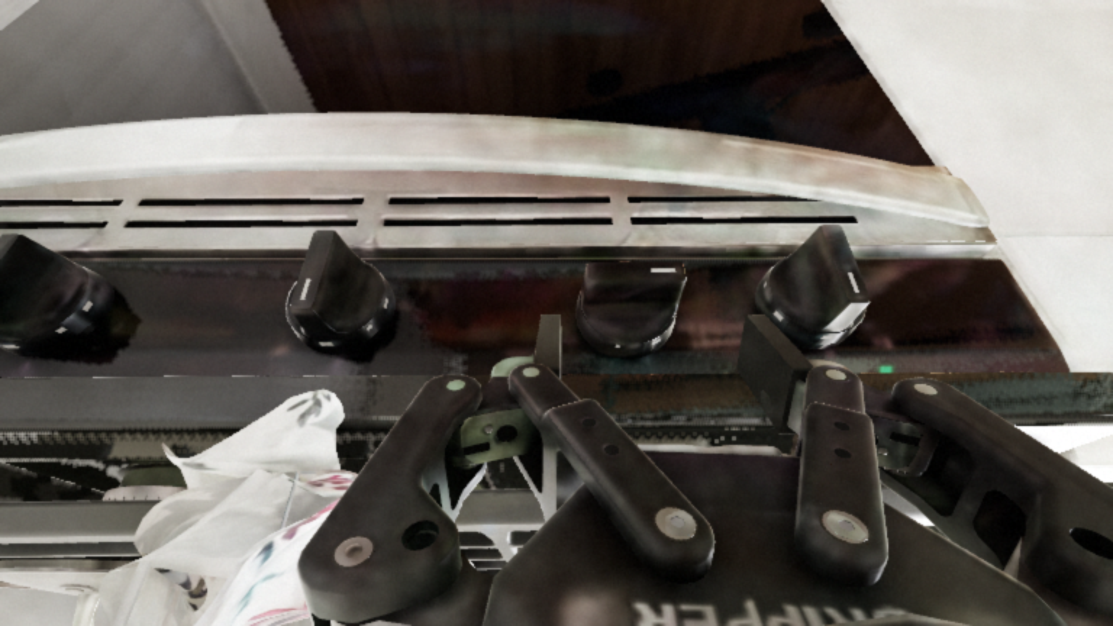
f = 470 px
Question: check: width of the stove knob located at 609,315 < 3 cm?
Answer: No.

